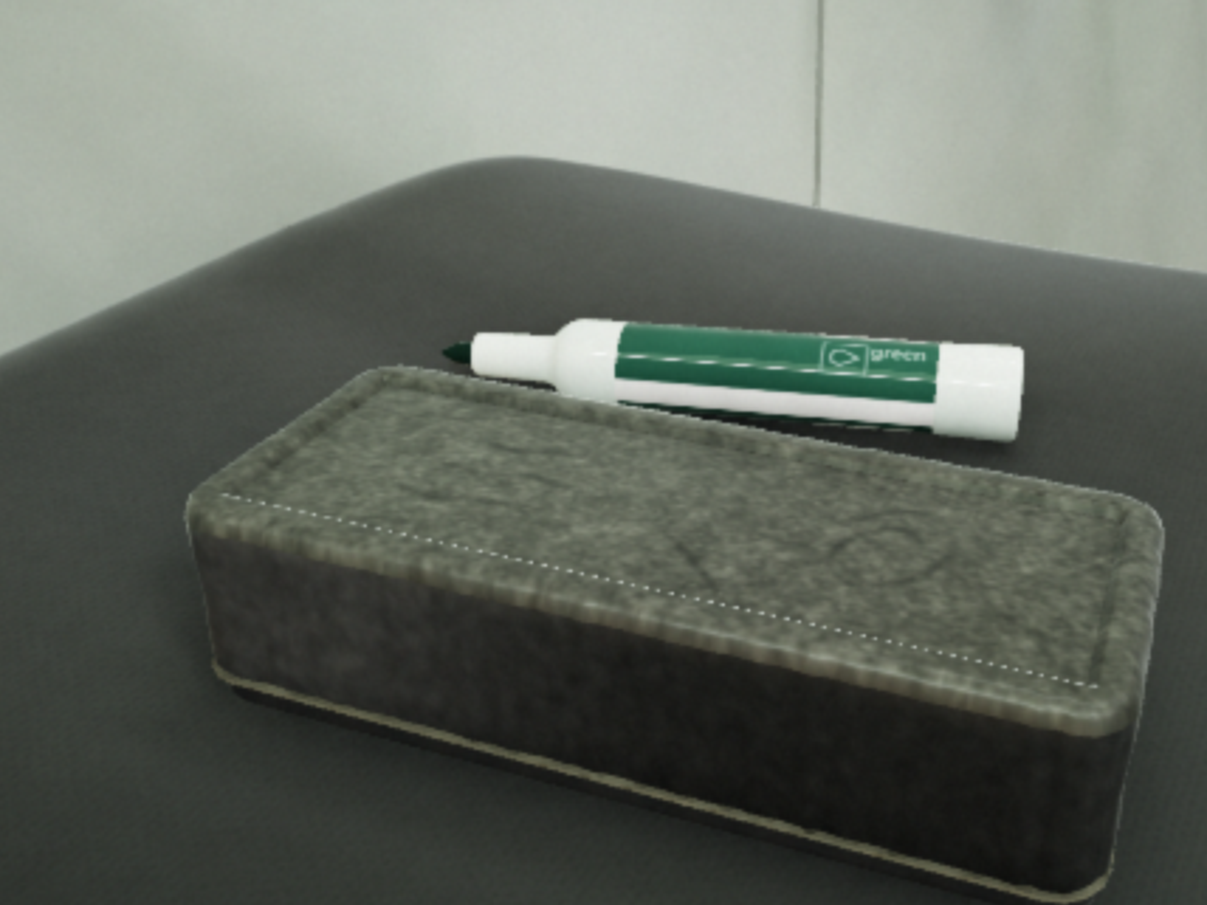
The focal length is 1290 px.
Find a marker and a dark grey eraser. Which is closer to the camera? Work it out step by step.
Marker: pixel (743, 373), depth ~ 25.3 cm
Dark grey eraser: pixel (362, 542), depth ~ 16.3 cm
Depths: 16.3 < 25.3
Closer: dark grey eraser
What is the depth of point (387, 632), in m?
0.166
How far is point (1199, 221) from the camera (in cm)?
147.8
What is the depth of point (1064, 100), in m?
1.034
